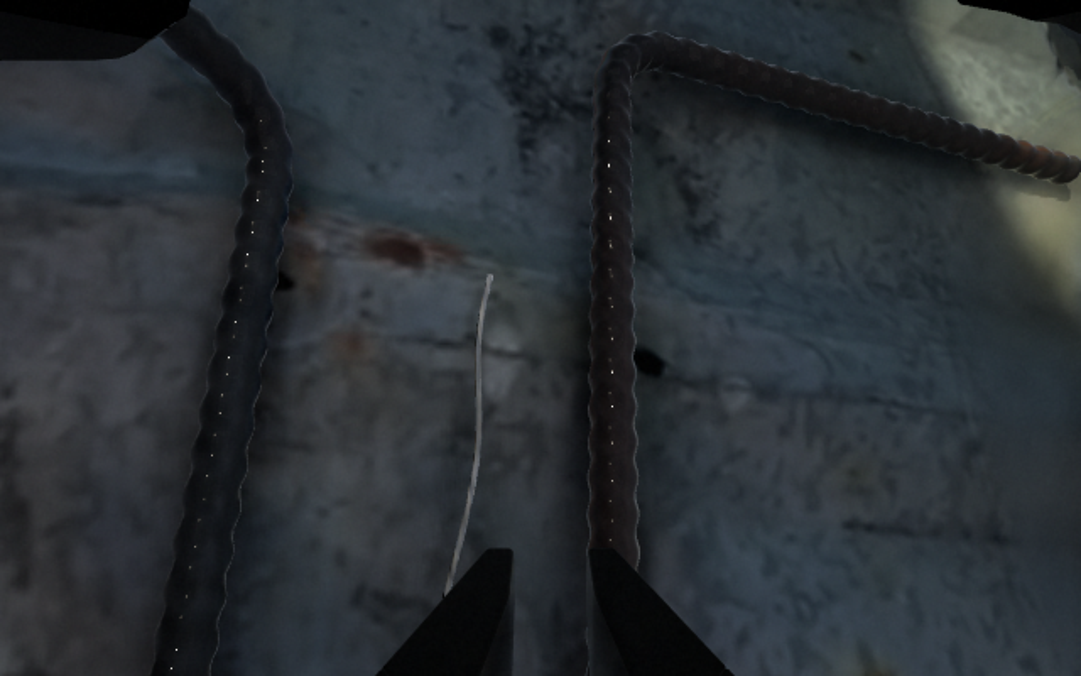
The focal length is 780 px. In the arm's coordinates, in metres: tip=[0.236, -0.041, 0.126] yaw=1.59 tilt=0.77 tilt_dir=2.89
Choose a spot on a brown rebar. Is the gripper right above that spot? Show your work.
Brown rebar: at (610, 240)
Where the gripper would land: (469, 612)
Error right in the picture ≈ 0.029 m
Error up in the picture ≈ 0.089 m
Picture right, in the arm's axes = (cos(yaw), sin(yaw)) = (cos(1.59), sin(1.59)) = (-0.019, 1.000)
Picture up, in the arm's axes = (-sin(yaw), cos(yaw)) = (-1.000, -0.019)
Move = error right × picture right + error up × picture up = 0.029 × (-0.019, 1.000) + 0.089 × (-1.000, -0.019) = (-0.090, 0.027) m
Target = tip + move = (0.236, -0.041) + (-0.090, 0.027) = (0.146, -0.014) m
Distance to move = √((-0.090)² + 0.027²) = 0.094 m
Lined up (within 0.02 m)? 0.094 ≥ 0.02, so no
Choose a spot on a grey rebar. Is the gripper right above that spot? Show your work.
Grey rebar: at (230, 394)
Where the gripper would land: (469, 612)
Error right in the picture ≈ -0.056 m
Error up in the picture ≈ 0.040 m
Picture right, in the arm's axes = (cos(yaw), sin(yaw)) = (cos(1.59), sin(1.59)) = (-0.019, 1.000)
Picture up, in the arm's axes = (-sin(yaw), cos(yaw)) = (-1.000, -0.019)
Move = error right × picture right + error up × picture up = -0.056 × (-0.019, 1.000) + 0.040 × (-1.000, -0.019) = (-0.039, -0.057) m
Target = tip + move = (0.236, -0.041) + (-0.039, -0.057) = (0.197, -0.098) m
Distance to move = √((-0.039)² + (-0.057)²) = 0.069 m
Lined up (within 0.02 m)? 0.069 ≥ 0.02, so no
